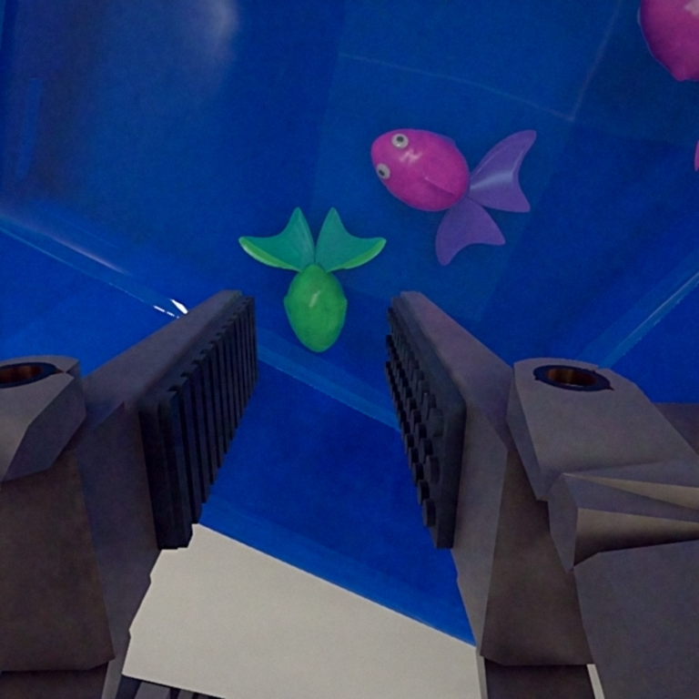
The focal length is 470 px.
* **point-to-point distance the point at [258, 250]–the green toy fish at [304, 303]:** 18 mm
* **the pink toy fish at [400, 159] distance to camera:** 103 mm
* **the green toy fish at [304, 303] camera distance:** 124 mm
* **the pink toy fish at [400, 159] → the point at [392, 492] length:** 84 mm
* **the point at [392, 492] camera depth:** 128 mm
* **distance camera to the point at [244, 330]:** 90 mm
